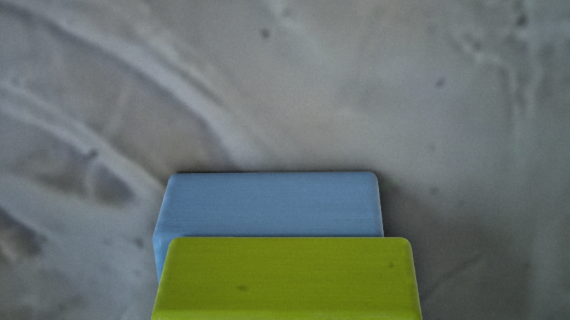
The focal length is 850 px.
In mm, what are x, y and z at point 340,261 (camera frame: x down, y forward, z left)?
(12, 98, -6)

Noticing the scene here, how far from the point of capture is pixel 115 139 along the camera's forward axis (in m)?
0.116

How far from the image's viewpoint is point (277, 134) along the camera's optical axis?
0.114m

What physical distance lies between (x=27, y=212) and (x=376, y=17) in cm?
5.7

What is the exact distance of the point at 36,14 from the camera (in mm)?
106

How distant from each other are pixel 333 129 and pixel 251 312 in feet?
0.105

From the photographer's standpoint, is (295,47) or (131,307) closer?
(295,47)

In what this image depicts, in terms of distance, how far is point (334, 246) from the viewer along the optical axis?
0.100m

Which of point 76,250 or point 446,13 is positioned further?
point 76,250

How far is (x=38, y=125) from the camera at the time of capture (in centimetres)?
11.5

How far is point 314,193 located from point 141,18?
3.1cm

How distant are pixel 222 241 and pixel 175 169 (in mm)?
20

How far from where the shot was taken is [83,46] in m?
0.108

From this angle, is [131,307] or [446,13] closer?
[446,13]

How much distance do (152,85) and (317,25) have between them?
0.91 inches

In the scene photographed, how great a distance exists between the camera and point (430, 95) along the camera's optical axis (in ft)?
0.362

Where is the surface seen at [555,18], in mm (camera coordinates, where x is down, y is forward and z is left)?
(-17, 104, -34)

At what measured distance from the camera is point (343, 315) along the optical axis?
3.56 inches

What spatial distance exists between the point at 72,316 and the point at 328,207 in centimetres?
4.9

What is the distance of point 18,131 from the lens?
11.5 cm

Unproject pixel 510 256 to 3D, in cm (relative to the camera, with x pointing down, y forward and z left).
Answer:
(1.4, 12.4, -3.3)
